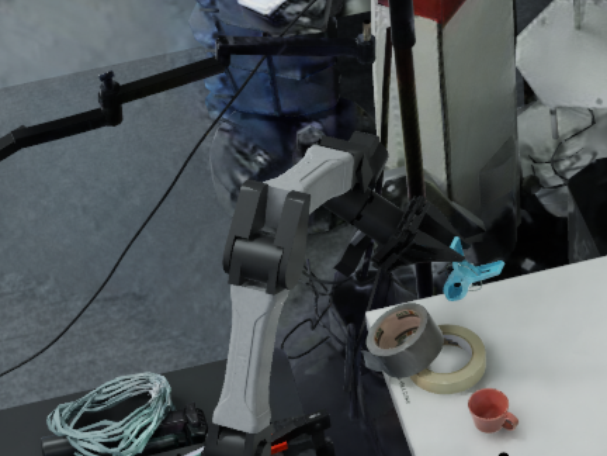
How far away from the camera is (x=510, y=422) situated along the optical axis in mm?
3623

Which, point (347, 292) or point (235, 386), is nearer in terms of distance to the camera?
point (235, 386)

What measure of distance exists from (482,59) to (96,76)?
1192 mm

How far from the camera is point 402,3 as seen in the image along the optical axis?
373.5 centimetres

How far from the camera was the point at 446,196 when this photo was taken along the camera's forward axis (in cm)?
447.1

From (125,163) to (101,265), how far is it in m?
0.283

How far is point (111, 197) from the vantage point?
5082mm

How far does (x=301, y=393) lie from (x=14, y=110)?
1036 mm

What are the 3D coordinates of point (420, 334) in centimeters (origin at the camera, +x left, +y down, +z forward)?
(-16.8, 15.2, 364.2)

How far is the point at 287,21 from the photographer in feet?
15.697

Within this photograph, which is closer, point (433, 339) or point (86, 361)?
point (433, 339)

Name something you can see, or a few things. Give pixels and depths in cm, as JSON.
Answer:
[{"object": "beige masking tape roll", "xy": [432, 384], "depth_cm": 366.1}, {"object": "grey duct tape roll", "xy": [399, 324], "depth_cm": 372.2}]

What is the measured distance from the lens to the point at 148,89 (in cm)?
356.9

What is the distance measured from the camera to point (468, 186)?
4553 mm

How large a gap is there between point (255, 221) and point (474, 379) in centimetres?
52.9

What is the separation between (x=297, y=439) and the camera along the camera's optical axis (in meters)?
3.564

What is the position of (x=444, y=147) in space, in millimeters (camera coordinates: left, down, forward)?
(-256, -147, 4620)
